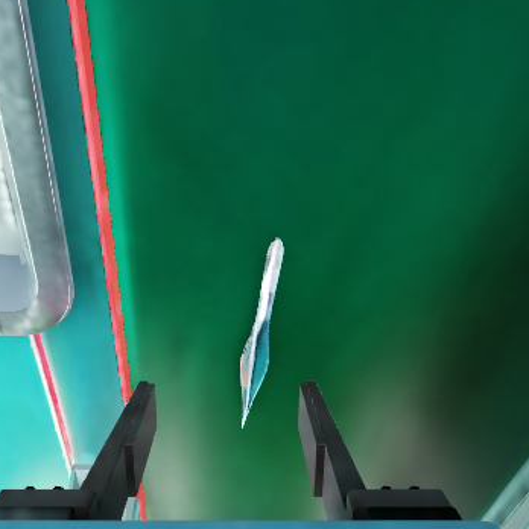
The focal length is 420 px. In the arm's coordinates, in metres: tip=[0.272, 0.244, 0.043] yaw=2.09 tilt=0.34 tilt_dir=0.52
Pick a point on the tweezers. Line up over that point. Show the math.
Tweezers: at (254, 376)
Spot straight below the gripper: (228, 348)
Offset right in the picture: about 0.014 m
Offset up in the picture: about -0.015 m
Picture right, in the arm's axes = (cos(yaw), sin(yaw)) = (cos(2.09), sin(2.09)) = (-0.496, 0.868)
Picture up, in the arm's axes = (-sin(yaw), cos(yaw)) = (-0.868, -0.496)
Move = offset right * picture right + offset up * picture up = 0.014 * (-0.496, 0.868) + (-0.015) * (-0.868, -0.496) = (0.006, 0.020) m
New position = tip + move = (0.272, 0.244) + (0.006, 0.020) = (0.278, 0.264) m
Distance to move = sqrt(0.006^2 + 0.020^2) = 0.021 m
Lined up before the move (within 0.02 m)? 0.021 >= 0.02, so no
